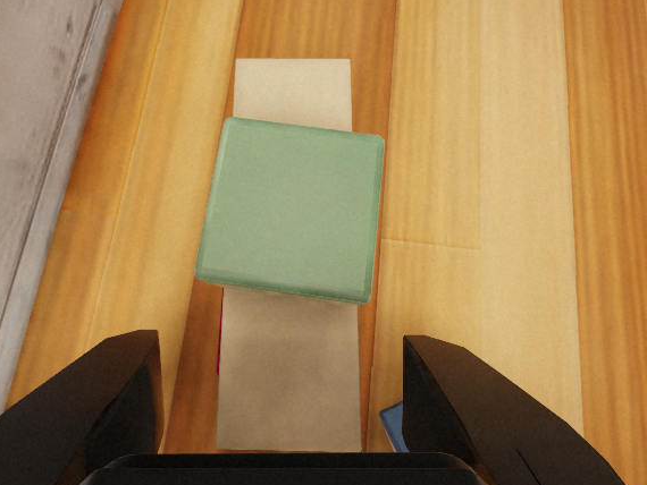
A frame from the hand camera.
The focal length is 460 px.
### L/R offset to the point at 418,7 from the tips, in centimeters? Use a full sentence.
The TCP must translate sideways to align with the point at 418,7, by 5.1 centimeters to the right.

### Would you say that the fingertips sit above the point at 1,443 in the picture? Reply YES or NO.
YES.

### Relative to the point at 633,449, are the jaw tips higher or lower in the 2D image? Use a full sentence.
In the 2D image, the jaw tips appear higher than the point at 633,449.

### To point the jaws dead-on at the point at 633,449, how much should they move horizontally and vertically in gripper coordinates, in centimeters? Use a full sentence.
It's 9.9 centimeters to the right and 3.7 centimeters down in the gripper's frame.

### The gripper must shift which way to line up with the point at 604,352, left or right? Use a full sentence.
To reach the point at 604,352, the hand has to go right.

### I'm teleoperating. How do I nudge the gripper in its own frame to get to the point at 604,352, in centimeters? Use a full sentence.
You'd move 9.6 centimeters to the right, 1.4 centimeters down and 3.4 centimeters forward.

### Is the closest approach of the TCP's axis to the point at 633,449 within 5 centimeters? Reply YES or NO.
NO

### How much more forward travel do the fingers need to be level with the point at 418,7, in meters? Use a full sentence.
The approach-axis offset between the TCP and the point at 418,7 is 0.089 meters.

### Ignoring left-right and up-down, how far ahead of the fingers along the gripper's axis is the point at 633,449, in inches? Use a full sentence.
For the fingertips to be even with the point at 633,449, the arm must advance 0.9 inches.

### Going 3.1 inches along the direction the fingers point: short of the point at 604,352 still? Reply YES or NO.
NO

